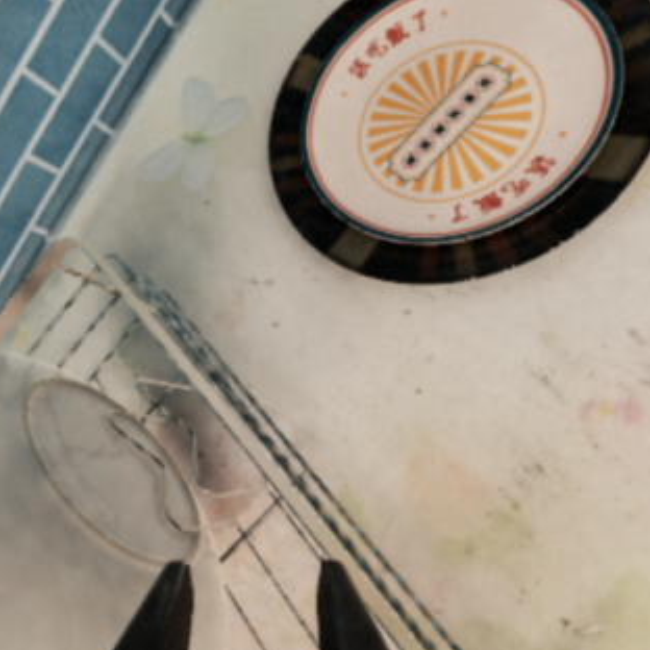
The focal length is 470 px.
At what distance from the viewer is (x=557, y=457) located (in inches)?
10.59

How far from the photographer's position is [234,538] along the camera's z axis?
0.318 meters

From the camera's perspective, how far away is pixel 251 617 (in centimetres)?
30.6

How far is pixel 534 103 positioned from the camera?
28.8cm

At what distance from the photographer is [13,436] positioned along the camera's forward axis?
0.175 metres

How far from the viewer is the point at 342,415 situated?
0.308 meters

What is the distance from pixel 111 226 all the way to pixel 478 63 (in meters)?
0.319

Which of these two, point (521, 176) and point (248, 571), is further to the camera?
point (248, 571)

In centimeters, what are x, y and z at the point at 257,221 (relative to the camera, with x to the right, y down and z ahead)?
(-5.9, -8.2, 35.3)

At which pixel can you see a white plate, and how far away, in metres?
(432, 159), 0.302 metres

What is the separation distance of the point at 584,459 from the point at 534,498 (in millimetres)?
32

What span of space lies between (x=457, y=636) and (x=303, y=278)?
22.3 centimetres

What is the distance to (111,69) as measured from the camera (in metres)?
0.414

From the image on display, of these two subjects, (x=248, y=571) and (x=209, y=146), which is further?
(x=209, y=146)

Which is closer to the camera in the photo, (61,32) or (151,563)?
(151,563)

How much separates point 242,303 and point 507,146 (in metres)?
0.199

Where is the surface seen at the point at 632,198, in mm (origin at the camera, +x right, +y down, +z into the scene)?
(159, -71, 277)

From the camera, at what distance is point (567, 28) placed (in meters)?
0.281
